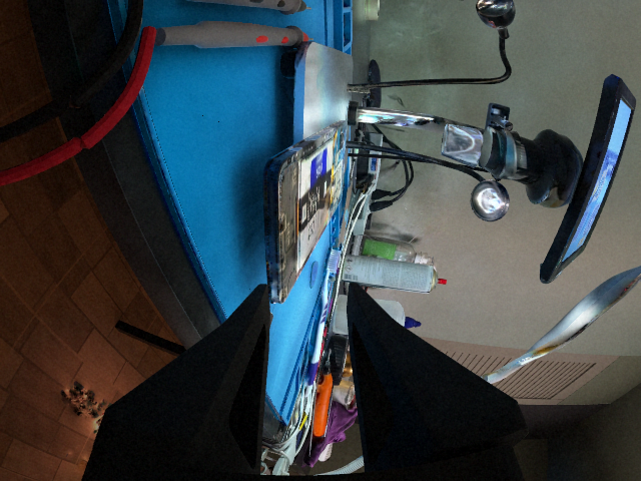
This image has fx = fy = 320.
<question>How far away from the viewer does the phone at (289, 205) sit?</question>
<answer>I'd say 14.1 cm.</answer>
<question>42 cm: is the microscope at (588, 181) farther than that from the camera?</question>
<answer>no</answer>
<question>Check the photo: how much farther is the white aerosol can at (405, 273) than the white clamp lamp at (612, 285)?</question>
<answer>Just about 28.3 cm.</answer>
<question>How much further from the camera does the surface at (276, 107) appear to be than the surface at (283, 182)?</question>
<answer>3.8 cm farther.</answer>
<question>Which lies at the greater depth: the surface at (258, 385) or the surface at (220, 350)?</question>
<answer>The surface at (258, 385) is further.</answer>
<question>Taking depth into account, what's the distance between the microscope at (588, 181) and the white clamp lamp at (612, 285)?</question>
<answer>About 17.5 cm.</answer>
<question>From where this photo was taken, how far away is the surface at (268, 373)?</question>
<answer>23.0 cm or so.</answer>
